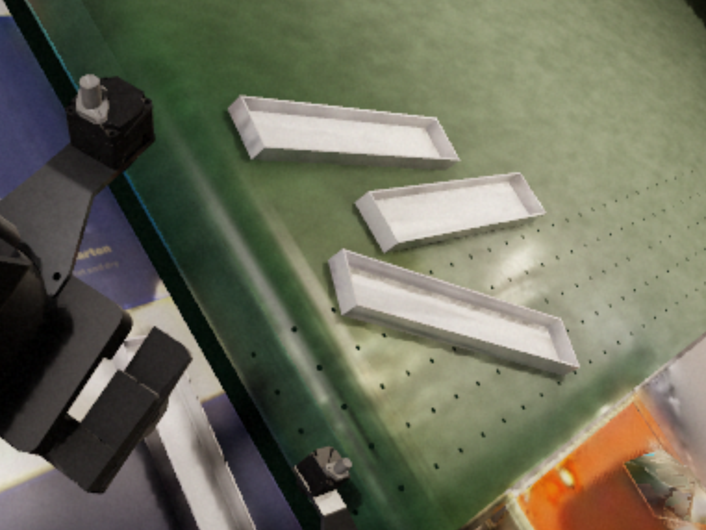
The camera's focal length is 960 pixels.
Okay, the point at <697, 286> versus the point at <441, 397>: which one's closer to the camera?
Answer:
The point at <441, 397>
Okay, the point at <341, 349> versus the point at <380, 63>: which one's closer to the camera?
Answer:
The point at <341, 349>
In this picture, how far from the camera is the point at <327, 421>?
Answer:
76.9 cm
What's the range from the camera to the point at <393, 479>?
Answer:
76.3 cm
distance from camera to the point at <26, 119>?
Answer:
82.9 cm
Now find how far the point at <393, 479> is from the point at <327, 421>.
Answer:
6.6 cm
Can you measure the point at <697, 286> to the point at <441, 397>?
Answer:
65.0 cm
